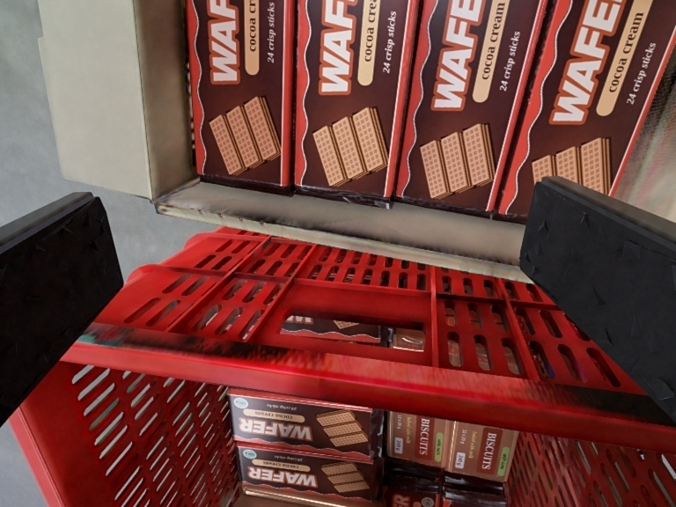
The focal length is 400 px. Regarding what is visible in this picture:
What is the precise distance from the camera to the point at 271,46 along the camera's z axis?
0.974ft

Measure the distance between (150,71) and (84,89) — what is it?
0.179 ft

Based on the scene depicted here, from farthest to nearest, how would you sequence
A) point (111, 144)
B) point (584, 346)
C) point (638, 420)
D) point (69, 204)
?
point (111, 144)
point (584, 346)
point (638, 420)
point (69, 204)

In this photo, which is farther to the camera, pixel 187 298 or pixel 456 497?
pixel 456 497

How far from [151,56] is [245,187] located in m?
0.119

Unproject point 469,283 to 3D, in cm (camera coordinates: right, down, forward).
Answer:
(10.3, 2.4, 31.4)

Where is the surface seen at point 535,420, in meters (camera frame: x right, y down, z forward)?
(0.087, 0.073, 0.175)

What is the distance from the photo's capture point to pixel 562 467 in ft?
1.240

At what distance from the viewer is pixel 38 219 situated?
0.071m

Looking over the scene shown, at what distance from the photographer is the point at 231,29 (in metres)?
0.298

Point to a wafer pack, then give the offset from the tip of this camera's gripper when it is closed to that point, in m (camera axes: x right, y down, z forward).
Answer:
(229, 50), offset (-0.080, -0.150, 0.212)

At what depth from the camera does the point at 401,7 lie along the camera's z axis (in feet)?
0.902

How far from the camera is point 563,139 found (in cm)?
30.5

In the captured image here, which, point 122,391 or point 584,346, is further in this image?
point 122,391

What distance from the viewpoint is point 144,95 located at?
0.280 metres

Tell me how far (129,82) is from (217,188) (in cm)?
10.5

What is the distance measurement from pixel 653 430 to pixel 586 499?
0.224 m

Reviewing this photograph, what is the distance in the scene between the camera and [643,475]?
262 mm
